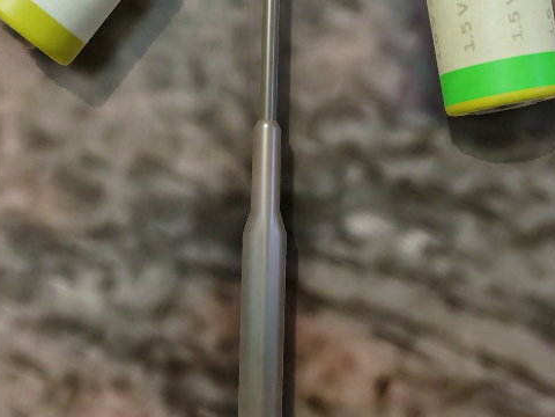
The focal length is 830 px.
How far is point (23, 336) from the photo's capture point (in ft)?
0.35

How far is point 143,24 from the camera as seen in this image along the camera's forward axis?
10.6cm

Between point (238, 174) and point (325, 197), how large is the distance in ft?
0.04

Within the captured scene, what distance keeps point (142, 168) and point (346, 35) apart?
0.03m

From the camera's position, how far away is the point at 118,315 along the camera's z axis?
10.7 centimetres

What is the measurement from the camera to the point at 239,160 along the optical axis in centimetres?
10.7

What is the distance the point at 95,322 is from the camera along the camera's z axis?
10.7 cm

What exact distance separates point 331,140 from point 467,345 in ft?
0.11

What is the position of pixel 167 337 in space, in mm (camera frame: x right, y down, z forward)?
(-14, 17, 108)

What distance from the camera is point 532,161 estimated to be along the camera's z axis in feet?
0.35

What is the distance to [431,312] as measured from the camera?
109mm

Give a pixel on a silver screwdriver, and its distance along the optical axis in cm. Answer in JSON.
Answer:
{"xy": [268, 236], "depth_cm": 10.0}

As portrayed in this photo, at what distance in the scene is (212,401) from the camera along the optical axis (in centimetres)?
10.8

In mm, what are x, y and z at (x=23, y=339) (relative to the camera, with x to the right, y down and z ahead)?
(-33, 17, 107)
